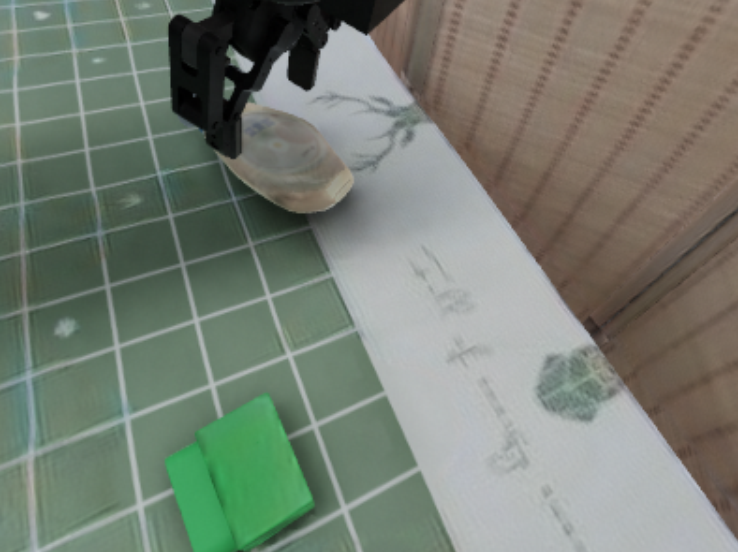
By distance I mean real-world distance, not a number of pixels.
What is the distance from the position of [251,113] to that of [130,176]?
0.112 meters

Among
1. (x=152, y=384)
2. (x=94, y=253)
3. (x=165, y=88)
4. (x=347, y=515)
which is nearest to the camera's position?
(x=347, y=515)

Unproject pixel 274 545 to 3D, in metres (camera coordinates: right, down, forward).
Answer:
(-0.048, 0.141, 0.260)

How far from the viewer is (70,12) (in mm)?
494

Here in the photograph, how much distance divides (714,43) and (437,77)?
12.89 inches

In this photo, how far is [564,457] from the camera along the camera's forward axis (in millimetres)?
288

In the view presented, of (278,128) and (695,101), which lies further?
(695,101)

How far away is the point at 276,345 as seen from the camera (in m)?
0.316

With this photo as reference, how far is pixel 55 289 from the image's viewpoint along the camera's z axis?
0.328 meters

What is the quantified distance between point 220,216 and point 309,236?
0.239 feet

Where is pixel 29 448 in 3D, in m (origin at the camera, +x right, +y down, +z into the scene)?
(-0.186, 0.093, 0.279)

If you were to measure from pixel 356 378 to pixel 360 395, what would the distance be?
11 mm

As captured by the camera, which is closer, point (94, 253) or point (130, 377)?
point (130, 377)

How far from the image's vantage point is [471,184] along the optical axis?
1.319ft

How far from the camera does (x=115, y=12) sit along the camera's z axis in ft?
1.640

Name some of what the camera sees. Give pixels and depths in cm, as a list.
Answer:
- green toy block (221, 519): 24.0 cm

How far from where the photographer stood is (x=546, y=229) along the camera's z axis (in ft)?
2.384

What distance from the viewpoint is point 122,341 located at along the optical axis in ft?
1.024
